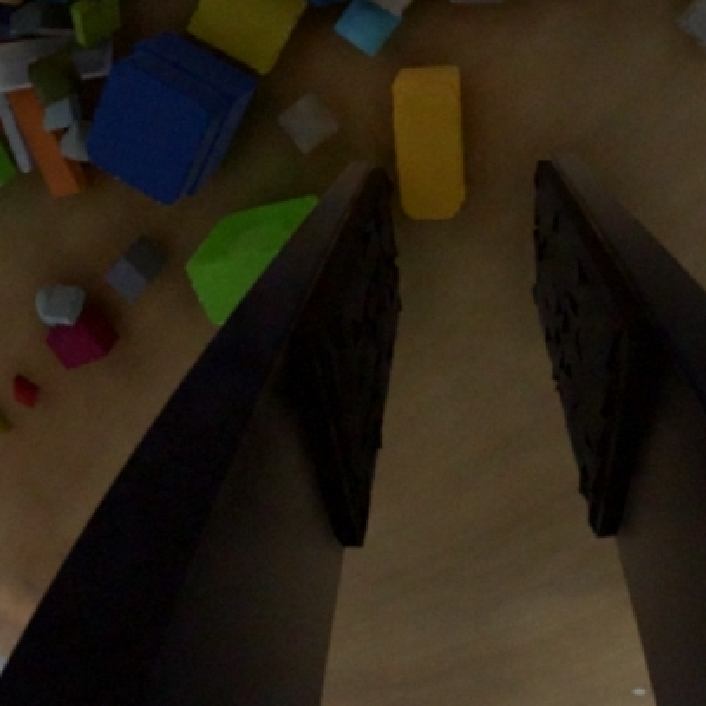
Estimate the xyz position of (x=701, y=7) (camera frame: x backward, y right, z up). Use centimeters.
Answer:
(-6.5, 5.3, 5.3)

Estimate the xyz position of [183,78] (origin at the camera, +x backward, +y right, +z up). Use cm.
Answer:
(-7.7, -2.7, 4.0)

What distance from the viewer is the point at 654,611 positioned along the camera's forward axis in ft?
0.123

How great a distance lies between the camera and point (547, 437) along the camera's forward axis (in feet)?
0.440

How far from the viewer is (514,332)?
0.378ft

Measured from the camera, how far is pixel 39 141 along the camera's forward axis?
3.79 inches

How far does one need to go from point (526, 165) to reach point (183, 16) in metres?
0.067

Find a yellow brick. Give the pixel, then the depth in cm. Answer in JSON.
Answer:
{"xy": [436, 87], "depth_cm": 7.2}

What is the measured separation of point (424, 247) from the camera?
0.347 ft

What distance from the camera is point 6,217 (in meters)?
0.117

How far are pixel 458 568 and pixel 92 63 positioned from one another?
0.564 ft

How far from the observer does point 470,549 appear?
0.169 meters

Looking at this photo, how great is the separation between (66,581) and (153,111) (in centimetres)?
7.1

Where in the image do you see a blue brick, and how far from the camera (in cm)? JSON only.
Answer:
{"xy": [163, 132], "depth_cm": 7.8}

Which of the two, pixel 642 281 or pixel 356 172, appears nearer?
pixel 642 281

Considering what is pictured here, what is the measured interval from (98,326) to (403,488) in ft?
0.290

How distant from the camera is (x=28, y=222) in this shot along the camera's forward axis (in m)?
0.117

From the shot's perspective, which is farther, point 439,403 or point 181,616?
point 439,403

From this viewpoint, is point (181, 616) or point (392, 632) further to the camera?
point (392, 632)
